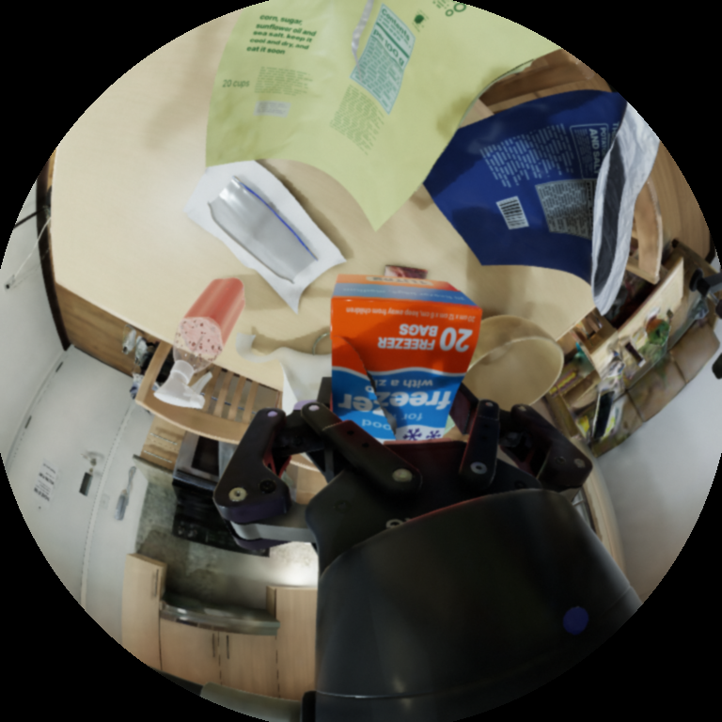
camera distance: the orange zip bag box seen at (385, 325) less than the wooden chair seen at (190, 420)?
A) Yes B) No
A)
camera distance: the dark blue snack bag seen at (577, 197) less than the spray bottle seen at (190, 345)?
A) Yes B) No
A)
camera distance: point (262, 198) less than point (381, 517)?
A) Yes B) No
B)
